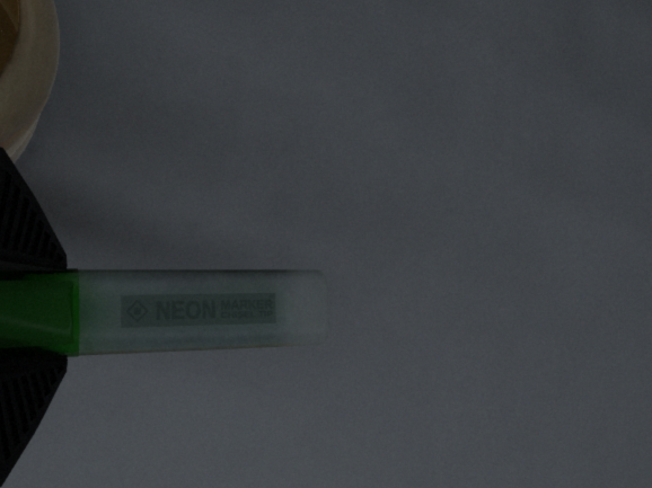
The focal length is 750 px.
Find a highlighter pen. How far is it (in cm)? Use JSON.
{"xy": [203, 295], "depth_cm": 21.4}
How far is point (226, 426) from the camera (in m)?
0.354
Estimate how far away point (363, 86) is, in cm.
39.9
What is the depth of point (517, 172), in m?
0.439
